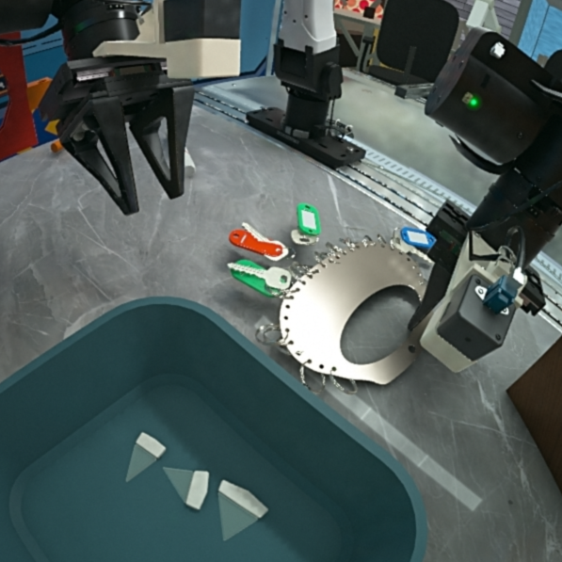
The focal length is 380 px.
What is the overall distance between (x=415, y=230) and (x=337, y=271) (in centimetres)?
13.0

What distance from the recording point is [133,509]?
0.600 ft

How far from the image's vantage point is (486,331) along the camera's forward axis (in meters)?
0.164

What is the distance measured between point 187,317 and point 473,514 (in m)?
0.236

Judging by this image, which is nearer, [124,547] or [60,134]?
[124,547]

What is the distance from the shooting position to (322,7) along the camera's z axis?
0.372 m

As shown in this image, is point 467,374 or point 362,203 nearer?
point 467,374

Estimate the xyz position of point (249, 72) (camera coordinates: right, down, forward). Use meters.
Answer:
(-0.072, -0.483, 0.780)

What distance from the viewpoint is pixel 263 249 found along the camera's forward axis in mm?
326

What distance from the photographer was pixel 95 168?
22.6cm

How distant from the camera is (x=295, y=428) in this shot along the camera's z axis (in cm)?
19.5

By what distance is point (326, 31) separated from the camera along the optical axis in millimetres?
400

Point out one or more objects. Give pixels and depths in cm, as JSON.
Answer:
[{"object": "shard", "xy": [188, 479], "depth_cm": 19.9}, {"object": "grey keyring", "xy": [314, 311], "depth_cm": 29.0}, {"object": "teal tub", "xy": [63, 529], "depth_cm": 16.4}, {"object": "key", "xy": [256, 246], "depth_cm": 32.7}]

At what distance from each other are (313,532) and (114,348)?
163mm

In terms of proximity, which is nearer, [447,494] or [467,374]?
[447,494]

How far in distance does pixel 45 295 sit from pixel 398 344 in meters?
0.310

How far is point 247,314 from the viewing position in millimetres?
304

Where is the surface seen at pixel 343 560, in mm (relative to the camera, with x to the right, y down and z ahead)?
(36, 163, 175)
